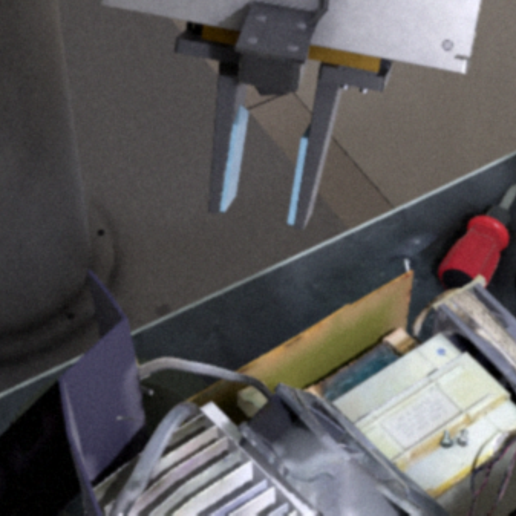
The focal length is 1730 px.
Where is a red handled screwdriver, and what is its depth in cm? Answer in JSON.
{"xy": [483, 244], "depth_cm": 101.3}
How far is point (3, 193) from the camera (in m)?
1.24
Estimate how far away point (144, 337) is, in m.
0.98
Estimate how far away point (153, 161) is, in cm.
149.7
